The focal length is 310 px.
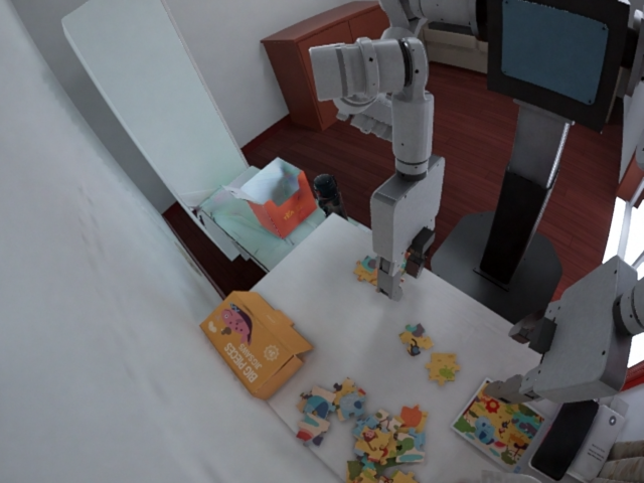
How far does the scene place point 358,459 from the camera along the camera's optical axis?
0.468 metres

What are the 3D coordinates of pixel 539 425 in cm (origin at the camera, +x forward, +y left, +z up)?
(40.6, -41.3, -34.8)

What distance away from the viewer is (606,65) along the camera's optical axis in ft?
1.042

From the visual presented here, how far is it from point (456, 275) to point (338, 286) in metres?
0.643

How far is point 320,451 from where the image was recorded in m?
0.498

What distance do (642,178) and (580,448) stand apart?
1801mm

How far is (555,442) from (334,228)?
719 millimetres

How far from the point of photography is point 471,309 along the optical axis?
0.592 meters

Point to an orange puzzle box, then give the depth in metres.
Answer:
(244, 346), 0.603 metres

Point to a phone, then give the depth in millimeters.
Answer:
(561, 453), 331 millimeters

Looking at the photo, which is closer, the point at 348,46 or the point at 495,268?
the point at 348,46

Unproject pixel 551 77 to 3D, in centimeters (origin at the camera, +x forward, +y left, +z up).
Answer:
(42.8, -45.6, 32.4)

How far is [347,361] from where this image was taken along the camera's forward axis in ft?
1.966

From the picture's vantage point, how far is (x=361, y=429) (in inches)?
19.70

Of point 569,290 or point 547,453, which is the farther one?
point 547,453

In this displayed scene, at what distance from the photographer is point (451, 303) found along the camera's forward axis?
61.4 cm

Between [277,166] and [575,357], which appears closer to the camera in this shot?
[575,357]

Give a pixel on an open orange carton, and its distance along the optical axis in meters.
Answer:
(294, 198), 1.128 meters

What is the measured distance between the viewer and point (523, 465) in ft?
1.220

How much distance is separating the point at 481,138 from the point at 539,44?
1728 millimetres
